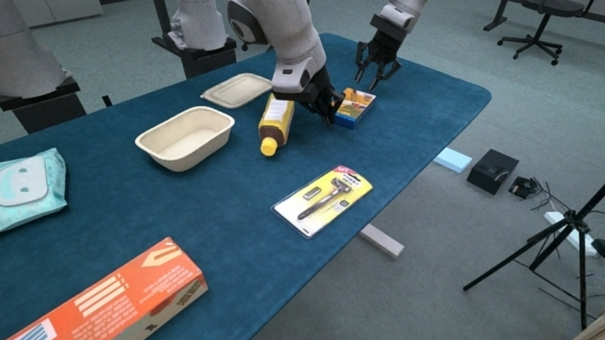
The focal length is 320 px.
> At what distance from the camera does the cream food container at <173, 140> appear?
About 28.2 in
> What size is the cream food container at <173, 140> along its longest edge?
About 7.4 in
